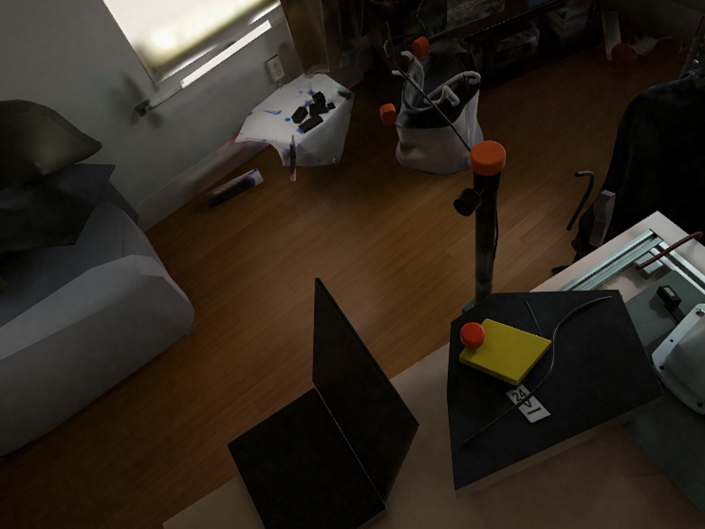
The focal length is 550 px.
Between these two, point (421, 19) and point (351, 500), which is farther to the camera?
point (421, 19)

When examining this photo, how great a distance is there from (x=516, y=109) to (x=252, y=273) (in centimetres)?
135.5

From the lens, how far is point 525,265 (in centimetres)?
199.8

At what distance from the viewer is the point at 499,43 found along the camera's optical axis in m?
2.408

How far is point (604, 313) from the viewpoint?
933 mm

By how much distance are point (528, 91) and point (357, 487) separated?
205.1 cm

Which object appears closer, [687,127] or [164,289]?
[687,127]

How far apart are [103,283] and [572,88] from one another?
2065 mm

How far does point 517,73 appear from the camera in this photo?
8.136 feet

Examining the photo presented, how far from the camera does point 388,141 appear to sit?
2.461 meters

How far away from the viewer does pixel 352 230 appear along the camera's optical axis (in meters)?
2.237

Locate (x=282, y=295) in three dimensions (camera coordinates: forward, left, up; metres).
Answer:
(2.134, 0.274, -0.122)

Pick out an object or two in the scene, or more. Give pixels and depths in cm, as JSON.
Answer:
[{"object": "laptop computer", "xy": [298, 481], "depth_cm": 99.4}, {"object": "metal clothes rack", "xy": [698, 43], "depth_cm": 135.2}, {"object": "emergency stop box", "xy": [491, 349], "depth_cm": 89.3}]

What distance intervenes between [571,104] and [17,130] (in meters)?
2.103

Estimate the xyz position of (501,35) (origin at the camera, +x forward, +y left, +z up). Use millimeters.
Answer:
(2431, -663, 1018)

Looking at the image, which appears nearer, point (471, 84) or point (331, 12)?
point (471, 84)

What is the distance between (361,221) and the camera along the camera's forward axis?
88.62 inches

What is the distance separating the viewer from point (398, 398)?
2.289 ft
